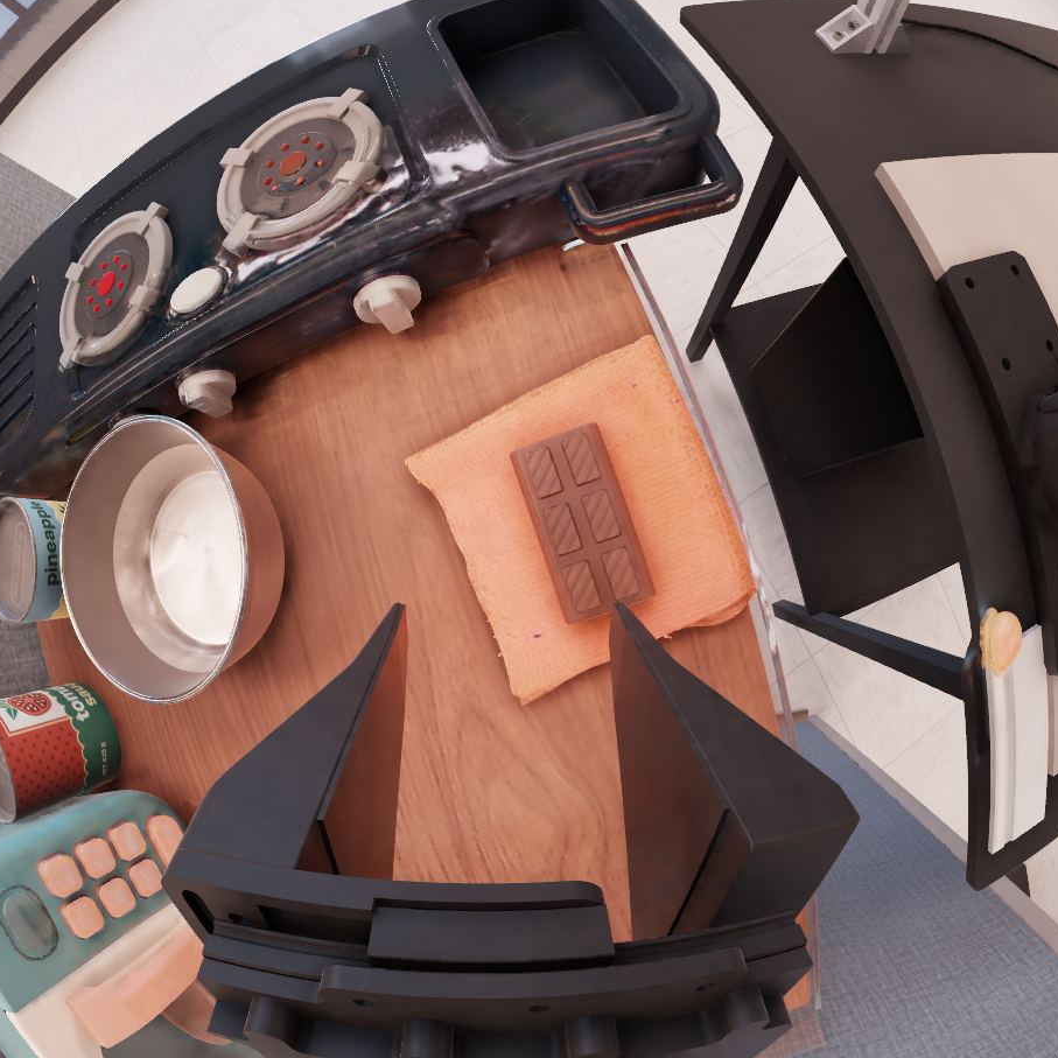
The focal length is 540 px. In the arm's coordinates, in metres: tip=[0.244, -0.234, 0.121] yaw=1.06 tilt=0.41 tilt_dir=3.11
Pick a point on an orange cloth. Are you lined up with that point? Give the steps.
Orange cloth: pixel (511, 589)
Where the gripper would land: (536, 597)
Offset right in the picture ≈ -0.009 m
Offset up in the picture ≈ 0.003 m
Picture right, in the arm's axes = (cos(yaw), sin(yaw)) = (cos(1.06), sin(1.06)) = (0.489, 0.872)
Picture up, in the arm's axes = (-sin(yaw), cos(yaw)) = (-0.872, 0.489)
Move = offset right * picture right + offset up * picture up = -0.009 * (0.489, 0.872) + 0.003 * (-0.872, 0.489) = (-0.007, -0.006) m
Goal = tip + move = (0.244, -0.234) + (-0.007, -0.006) = (0.237, -0.240) m
Length of the move = sqrt((-0.007)^2 + (-0.006)^2) = 0.009 m
Lined up (within 0.02 m)? 0.009 < 0.02, so yes
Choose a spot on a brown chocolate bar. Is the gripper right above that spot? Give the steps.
Brown chocolate bar: pixel (554, 496)
Where the gripper would land: (536, 597)
Offset right in the picture ≈ 0.008 m
Offset up in the picture ≈ 0.037 m
Picture right, in the arm's axes = (cos(yaw), sin(yaw)) = (cos(1.06), sin(1.06)) = (0.489, 0.872)
Picture up, in the arm's axes = (-sin(yaw), cos(yaw)) = (-0.872, 0.489)
Move = offset right * picture right + offset up * picture up = 0.008 * (0.489, 0.872) + 0.037 * (-0.872, 0.489) = (-0.028, 0.025) m
Goal = tip + move = (0.244, -0.234) + (-0.028, 0.025) = (0.216, -0.209) m
Length of the move = sqrt((-0.028)^2 + 0.025^2) = 0.038 m
Lined up (within 0.02 m)? 0.038 >= 0.02, so no
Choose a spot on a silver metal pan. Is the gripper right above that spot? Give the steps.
Silver metal pan: pixel (172, 624)
Where the gripper would land: (536, 597)
Offset right in the picture ≈ -0.180 m
Offset up in the picture ≈ -0.022 m
Picture right, in the arm's axes = (cos(yaw), sin(yaw)) = (cos(1.06), sin(1.06)) = (0.489, 0.872)
Picture up, in the arm's axes = (-sin(yaw), cos(yaw)) = (-0.872, 0.489)
Move = offset right * picture right + offset up * picture up = -0.180 * (0.489, 0.872) + (-0.022) * (-0.872, 0.489) = (-0.069, -0.168) m
Goal = tip + move = (0.244, -0.234) + (-0.069, -0.168) = (0.175, -0.402) m
Length of the move = sqrt((-0.069)^2 + (-0.168)^2) = 0.182 m
Lined up (within 0.02 m)? 0.182 >= 0.02, so no
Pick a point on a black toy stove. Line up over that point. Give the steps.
Black toy stove: pixel (306, 152)
Where the gripper would land: (536, 597)
Offset right in the picture ≈ -0.087 m
Offset up in the picture ≈ 0.182 m
Picture right, in the arm's axes = (cos(yaw), sin(yaw)) = (cos(1.06), sin(1.06)) = (0.489, 0.872)
Picture up, in the arm's axes = (-sin(yaw), cos(yaw)) = (-0.872, 0.489)
Move = offset right * picture right + offset up * picture up = -0.087 * (0.489, 0.872) + 0.182 * (-0.872, 0.489) = (-0.201, 0.013) m
Goal = tip + move = (0.244, -0.234) + (-0.201, 0.013) = (0.043, -0.221) m
Length of the move = sqrt((-0.201)^2 + 0.013^2) = 0.201 m
Lined up before the move (within 0.02 m)? 0.201 >= 0.02, so no
